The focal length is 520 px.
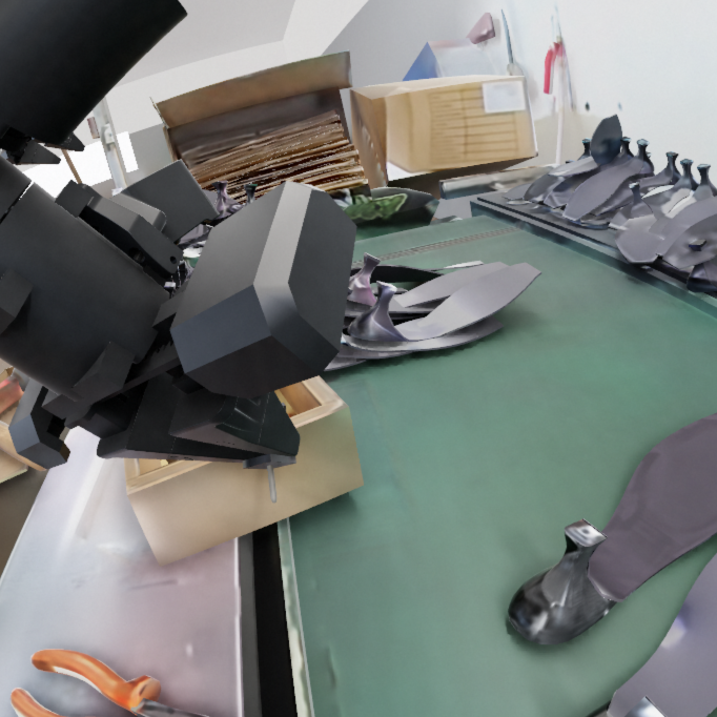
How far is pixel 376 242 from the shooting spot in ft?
3.381

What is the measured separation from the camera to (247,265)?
0.127 m

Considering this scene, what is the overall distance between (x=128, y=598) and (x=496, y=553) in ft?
0.754

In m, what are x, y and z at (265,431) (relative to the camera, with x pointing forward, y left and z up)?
(0.204, 0.037, -0.029)

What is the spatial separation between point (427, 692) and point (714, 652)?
0.483ft

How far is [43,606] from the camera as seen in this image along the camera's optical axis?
272mm

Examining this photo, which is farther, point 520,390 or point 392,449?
point 520,390

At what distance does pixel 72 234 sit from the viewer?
0.144 m

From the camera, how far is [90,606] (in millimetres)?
270

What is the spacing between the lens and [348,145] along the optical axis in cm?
114.2

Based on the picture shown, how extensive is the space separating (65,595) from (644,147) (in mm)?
1028

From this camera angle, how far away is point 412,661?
234 millimetres

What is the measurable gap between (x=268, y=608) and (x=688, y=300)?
563 mm

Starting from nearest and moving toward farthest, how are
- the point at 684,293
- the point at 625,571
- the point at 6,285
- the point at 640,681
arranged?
the point at 6,285 < the point at 640,681 < the point at 625,571 < the point at 684,293

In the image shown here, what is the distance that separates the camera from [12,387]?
498mm

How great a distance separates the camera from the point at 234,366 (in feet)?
0.428

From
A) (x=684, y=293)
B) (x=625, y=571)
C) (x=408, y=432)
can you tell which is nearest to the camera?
(x=625, y=571)

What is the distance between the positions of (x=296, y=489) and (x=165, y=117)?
114.2cm

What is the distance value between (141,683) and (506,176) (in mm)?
1234

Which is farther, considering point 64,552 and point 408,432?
point 408,432

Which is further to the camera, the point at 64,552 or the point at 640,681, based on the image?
the point at 64,552

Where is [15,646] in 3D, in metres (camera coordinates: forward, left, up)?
(0.240, 0.217, -0.182)

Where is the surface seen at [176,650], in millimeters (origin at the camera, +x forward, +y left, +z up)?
(237, 98, -159)
